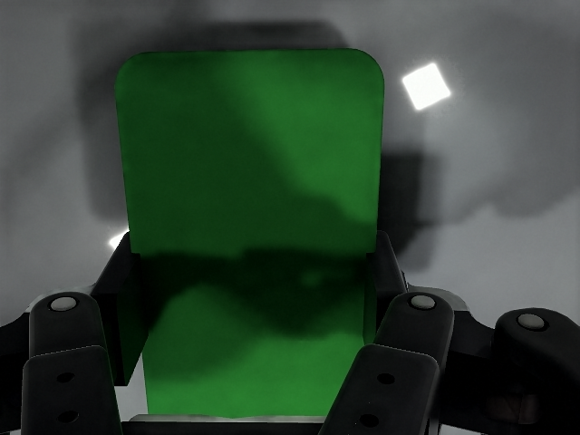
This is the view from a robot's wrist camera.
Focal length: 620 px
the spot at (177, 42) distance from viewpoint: 15.0 cm
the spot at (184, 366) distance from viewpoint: 15.2 cm
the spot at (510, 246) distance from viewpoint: 16.8 cm
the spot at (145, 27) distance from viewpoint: 14.8 cm
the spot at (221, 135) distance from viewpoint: 13.1 cm
